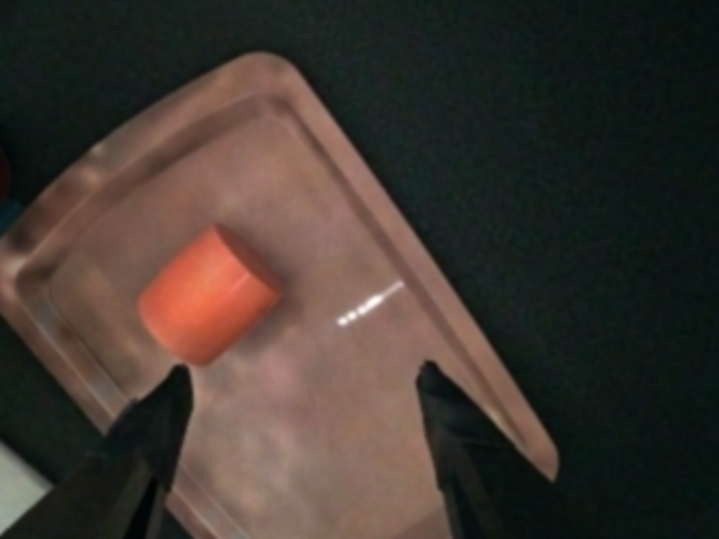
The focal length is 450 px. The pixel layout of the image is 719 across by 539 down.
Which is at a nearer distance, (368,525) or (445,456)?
(445,456)

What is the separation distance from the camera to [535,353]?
21.0 centimetres

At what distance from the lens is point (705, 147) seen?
201 mm

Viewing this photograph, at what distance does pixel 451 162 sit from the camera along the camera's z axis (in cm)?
18.8

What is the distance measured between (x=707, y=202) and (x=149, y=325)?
227 mm

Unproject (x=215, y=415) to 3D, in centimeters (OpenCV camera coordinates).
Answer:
(-6.4, 6.3, 19.2)

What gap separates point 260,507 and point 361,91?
186 mm

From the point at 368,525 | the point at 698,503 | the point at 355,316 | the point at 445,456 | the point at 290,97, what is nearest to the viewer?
the point at 445,456

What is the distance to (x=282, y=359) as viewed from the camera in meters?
0.19

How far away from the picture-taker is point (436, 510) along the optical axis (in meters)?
0.21

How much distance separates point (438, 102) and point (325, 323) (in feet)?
0.33

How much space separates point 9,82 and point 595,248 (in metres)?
0.25

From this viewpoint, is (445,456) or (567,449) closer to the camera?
(445,456)

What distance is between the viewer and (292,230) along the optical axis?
181 mm

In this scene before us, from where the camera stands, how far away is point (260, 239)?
180 mm

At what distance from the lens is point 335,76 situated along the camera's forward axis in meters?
0.18

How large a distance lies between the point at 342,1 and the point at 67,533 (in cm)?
18.2

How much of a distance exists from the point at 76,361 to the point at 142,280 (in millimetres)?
43

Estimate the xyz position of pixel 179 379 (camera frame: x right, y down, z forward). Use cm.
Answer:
(-4.7, 2.8, 11.2)

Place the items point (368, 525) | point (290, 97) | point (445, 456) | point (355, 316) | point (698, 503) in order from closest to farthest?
1. point (445, 456)
2. point (290, 97)
3. point (355, 316)
4. point (368, 525)
5. point (698, 503)

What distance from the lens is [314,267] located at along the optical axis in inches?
7.27

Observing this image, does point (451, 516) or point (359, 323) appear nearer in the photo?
point (451, 516)

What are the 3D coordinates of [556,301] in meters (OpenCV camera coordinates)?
(0.083, 0.014, 0.206)
